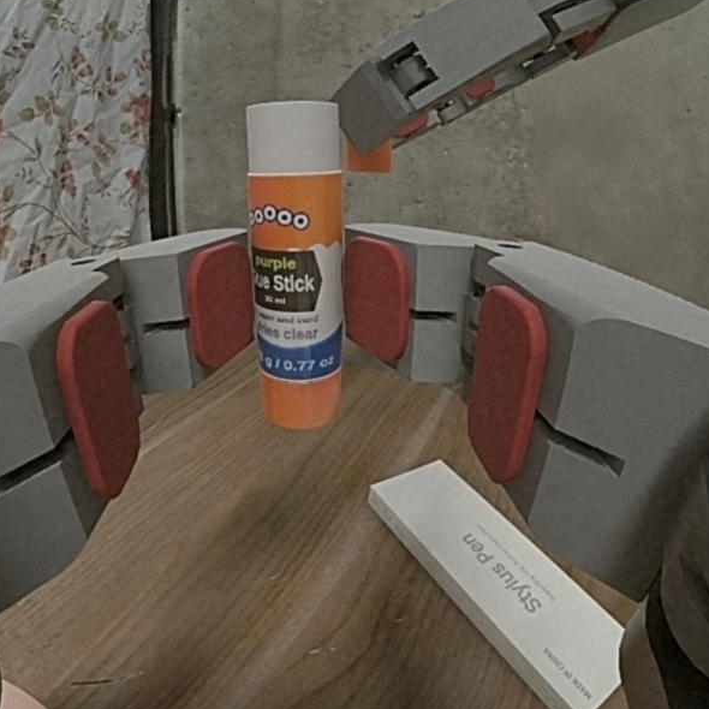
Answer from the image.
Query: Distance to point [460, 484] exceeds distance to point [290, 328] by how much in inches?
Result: Estimated 6.4 inches.
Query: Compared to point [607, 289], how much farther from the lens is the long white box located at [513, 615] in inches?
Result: 5.4 inches.
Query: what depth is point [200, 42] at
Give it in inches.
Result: Point [200, 42] sits about 25.6 inches away.
